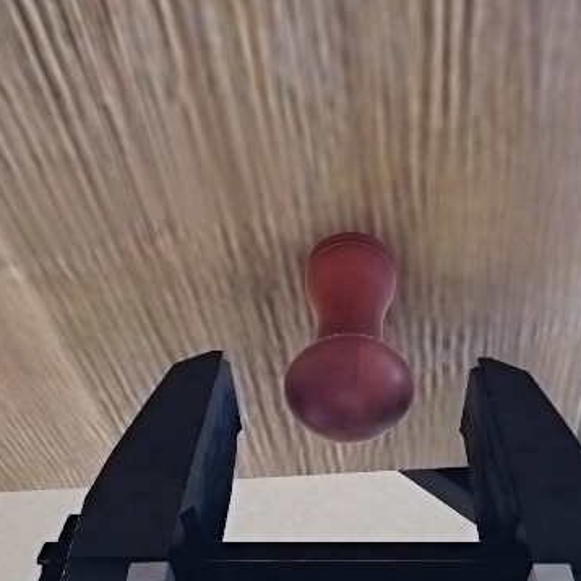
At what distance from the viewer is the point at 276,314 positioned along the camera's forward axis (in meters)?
0.18

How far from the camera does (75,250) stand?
17.1 centimetres

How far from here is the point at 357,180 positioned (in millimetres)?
148

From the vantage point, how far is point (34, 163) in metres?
0.15

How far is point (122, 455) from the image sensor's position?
10.4 cm

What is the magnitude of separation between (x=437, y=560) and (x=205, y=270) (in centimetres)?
10.5

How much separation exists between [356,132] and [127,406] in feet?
0.43

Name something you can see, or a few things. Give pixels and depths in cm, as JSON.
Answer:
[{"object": "small red pawn", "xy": [359, 289], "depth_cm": 14.4}]

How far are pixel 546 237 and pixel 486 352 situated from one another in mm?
47

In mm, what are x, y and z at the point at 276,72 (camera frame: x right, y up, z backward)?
(-3, 51, -132)

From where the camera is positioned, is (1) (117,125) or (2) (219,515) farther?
(1) (117,125)

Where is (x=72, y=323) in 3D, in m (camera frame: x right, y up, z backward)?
(-0.067, -0.010, -0.190)

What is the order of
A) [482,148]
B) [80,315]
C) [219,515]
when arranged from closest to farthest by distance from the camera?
[219,515], [482,148], [80,315]

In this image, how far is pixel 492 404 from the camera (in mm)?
108

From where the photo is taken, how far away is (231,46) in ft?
0.43

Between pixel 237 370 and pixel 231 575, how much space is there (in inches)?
4.03

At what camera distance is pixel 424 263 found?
0.535 feet

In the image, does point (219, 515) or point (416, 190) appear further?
point (416, 190)
